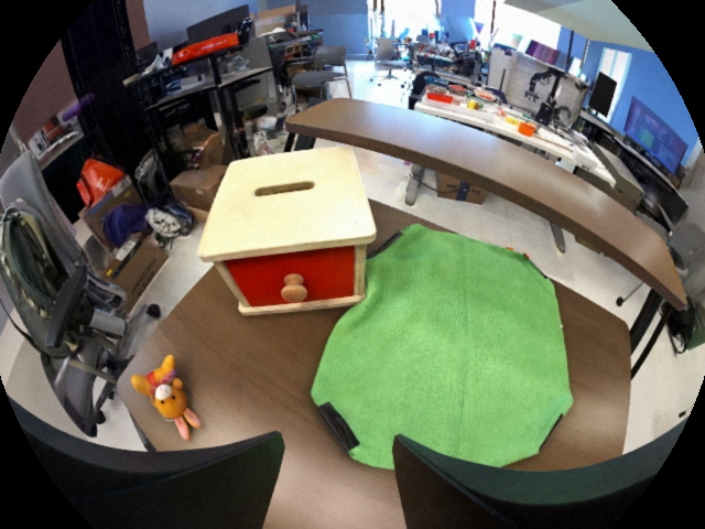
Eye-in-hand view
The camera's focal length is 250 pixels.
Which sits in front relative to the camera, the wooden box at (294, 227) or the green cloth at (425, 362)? wooden box
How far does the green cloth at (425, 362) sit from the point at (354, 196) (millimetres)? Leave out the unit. 173
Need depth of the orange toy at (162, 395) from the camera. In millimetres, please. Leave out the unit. 173
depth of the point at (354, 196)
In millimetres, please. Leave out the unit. 220
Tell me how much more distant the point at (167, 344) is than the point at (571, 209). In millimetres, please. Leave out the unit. 43
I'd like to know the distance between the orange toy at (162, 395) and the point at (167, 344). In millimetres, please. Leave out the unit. 82
